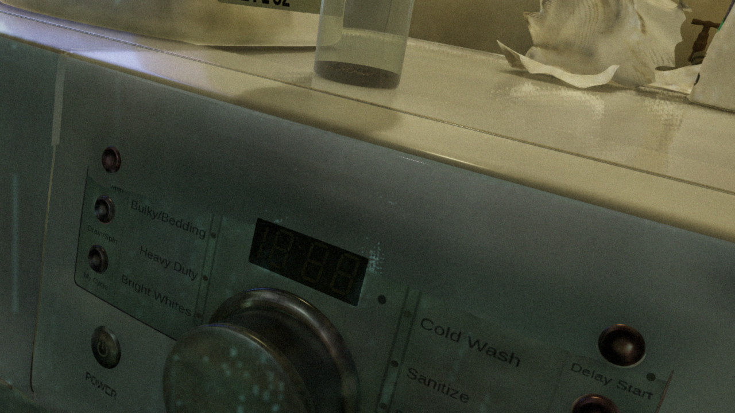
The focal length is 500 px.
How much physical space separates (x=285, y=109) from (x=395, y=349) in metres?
0.080

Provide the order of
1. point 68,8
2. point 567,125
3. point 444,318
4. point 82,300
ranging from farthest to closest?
point 68,8, point 567,125, point 82,300, point 444,318

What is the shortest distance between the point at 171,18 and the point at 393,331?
212 mm

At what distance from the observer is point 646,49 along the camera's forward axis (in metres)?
0.506

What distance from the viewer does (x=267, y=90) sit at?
17.8 cm

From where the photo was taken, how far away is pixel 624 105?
14.21 inches

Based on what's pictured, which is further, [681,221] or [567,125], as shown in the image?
[567,125]

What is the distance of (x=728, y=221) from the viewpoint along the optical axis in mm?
118

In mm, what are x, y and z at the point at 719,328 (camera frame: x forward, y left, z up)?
(113, -79, -28)

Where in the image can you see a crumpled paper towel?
[606, 50]

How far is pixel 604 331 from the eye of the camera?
121 mm

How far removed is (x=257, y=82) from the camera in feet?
0.621

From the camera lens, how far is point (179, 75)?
0.592 ft

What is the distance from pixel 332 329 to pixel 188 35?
7.74 inches

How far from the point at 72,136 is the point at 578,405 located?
196mm

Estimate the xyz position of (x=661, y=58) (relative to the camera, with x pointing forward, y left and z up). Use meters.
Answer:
(0.509, -0.299, 0.150)

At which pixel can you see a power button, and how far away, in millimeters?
[108,352], 193 millimeters

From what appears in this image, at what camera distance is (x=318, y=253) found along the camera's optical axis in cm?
15.1

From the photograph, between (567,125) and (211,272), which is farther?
(567,125)
